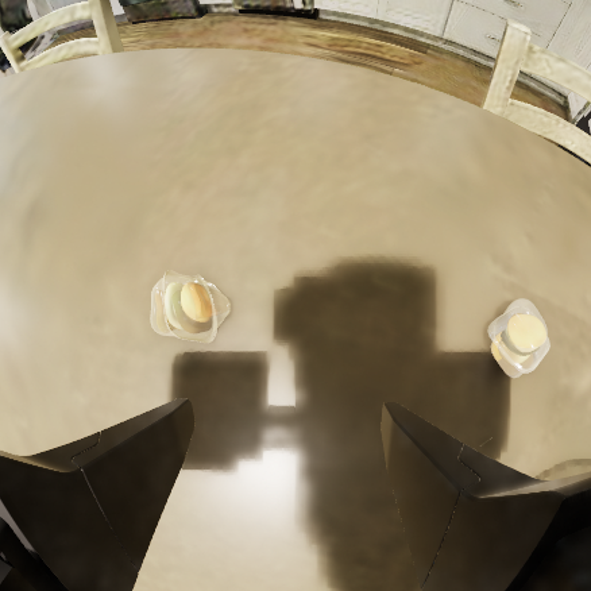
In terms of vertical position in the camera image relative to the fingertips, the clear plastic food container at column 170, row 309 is further up.
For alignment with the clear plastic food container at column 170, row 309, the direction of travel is left.
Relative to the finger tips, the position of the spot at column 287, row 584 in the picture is lower.
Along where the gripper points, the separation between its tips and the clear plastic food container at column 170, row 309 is 66 millimeters.
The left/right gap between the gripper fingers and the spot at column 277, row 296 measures 15 millimeters to the left.
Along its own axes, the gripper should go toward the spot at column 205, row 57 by 111 millimeters to the left and 257 millimeters up.
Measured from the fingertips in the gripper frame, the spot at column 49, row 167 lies 262 millimeters to the left, 143 millimeters up and 167 millimeters forward.
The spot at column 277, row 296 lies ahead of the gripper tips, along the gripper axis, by 103 millimeters.
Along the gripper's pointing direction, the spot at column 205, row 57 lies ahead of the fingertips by 229 millimeters.
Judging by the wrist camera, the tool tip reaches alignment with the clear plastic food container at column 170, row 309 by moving up.
